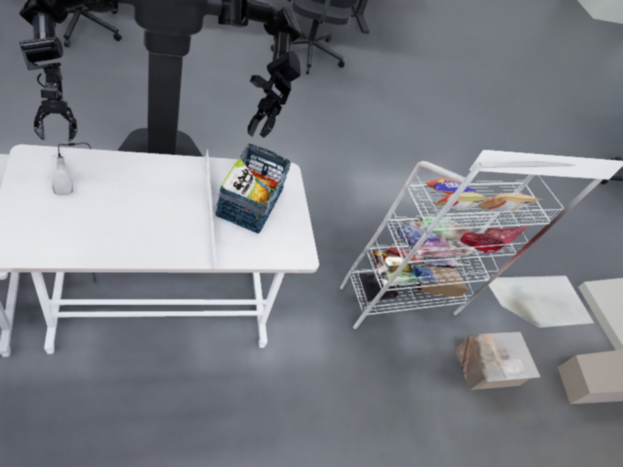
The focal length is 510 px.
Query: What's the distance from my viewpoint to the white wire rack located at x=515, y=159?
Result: 184 centimeters or so.
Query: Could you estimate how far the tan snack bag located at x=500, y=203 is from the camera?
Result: Looks like 211 centimeters.
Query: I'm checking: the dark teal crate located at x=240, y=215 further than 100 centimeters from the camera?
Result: Yep
